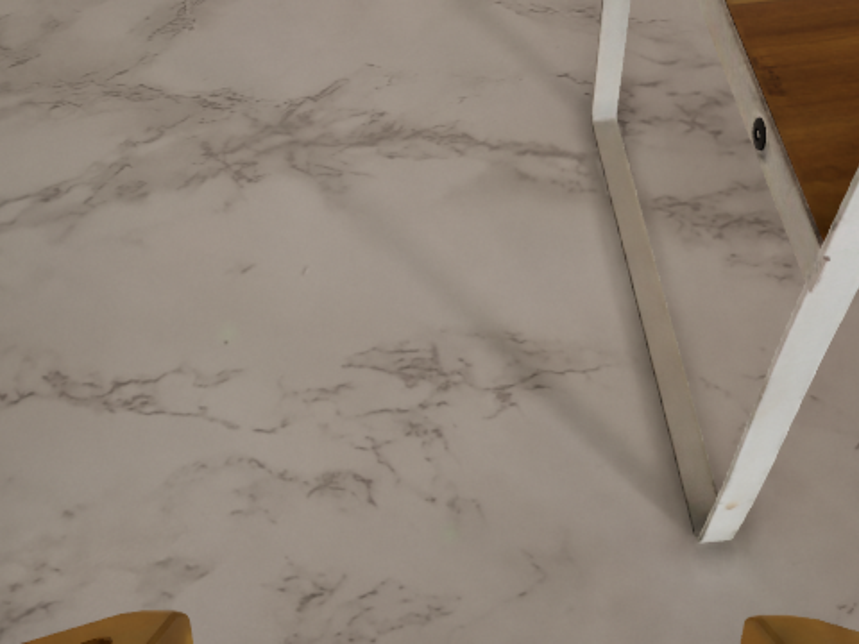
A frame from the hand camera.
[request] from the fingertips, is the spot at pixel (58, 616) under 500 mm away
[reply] Yes
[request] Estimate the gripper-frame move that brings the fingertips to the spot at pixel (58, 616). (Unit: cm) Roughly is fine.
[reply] The gripper should go 14 cm left, 17 cm down and 18 cm forward.
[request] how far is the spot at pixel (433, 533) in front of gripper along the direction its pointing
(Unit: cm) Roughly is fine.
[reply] Roughly 20 cm.
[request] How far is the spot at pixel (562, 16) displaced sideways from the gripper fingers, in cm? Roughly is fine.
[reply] My estimate is 5 cm right.
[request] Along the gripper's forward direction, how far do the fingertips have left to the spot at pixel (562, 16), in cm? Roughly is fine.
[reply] About 44 cm along the axis.
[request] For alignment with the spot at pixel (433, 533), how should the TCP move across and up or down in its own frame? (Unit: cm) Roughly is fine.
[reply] Go 1 cm left and 15 cm down.
